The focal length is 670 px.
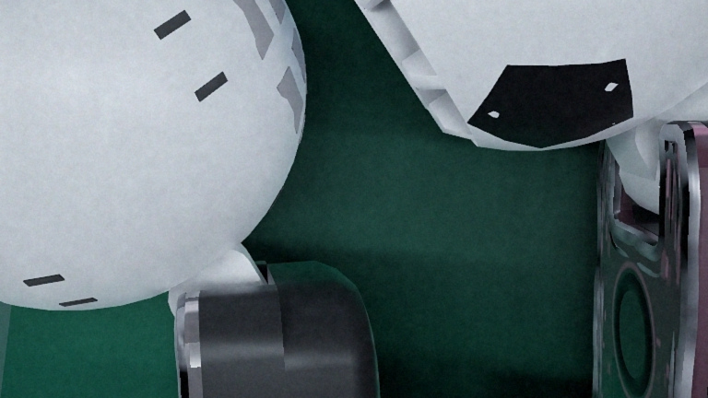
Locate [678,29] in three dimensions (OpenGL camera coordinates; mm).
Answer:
(33, 18, -69)

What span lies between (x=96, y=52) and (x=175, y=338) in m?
0.04

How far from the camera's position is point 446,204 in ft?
0.42

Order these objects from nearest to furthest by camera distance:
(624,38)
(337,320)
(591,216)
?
(624,38)
(337,320)
(591,216)

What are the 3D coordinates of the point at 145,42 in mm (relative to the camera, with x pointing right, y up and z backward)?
(-22, 17, -72)

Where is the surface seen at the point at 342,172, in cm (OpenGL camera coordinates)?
(-0.2, 0.5, -12.9)

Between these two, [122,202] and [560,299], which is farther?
[560,299]

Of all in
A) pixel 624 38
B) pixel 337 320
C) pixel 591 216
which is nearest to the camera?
pixel 624 38

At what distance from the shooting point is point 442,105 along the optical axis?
0.295ft

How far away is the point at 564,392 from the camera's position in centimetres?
12.6

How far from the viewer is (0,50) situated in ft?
0.22

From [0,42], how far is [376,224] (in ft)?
0.25

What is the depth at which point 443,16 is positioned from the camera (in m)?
0.07

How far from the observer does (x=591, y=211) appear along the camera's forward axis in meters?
0.12

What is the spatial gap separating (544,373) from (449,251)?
29mm

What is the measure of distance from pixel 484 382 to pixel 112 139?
0.283ft

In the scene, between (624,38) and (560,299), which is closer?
(624,38)

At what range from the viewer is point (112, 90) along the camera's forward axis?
0.231 feet

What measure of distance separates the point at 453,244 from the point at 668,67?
61mm

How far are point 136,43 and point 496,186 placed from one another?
75mm

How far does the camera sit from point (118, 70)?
7.1 cm

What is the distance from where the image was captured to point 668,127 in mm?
80
